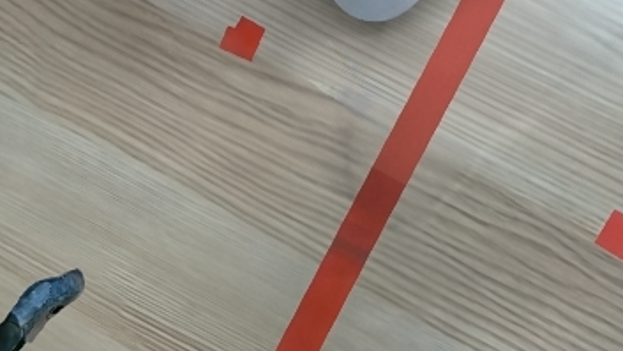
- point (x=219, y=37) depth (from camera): 614 mm
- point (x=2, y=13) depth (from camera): 626 mm
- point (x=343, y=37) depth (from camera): 607 mm
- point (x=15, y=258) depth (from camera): 626 mm
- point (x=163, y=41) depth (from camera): 617 mm
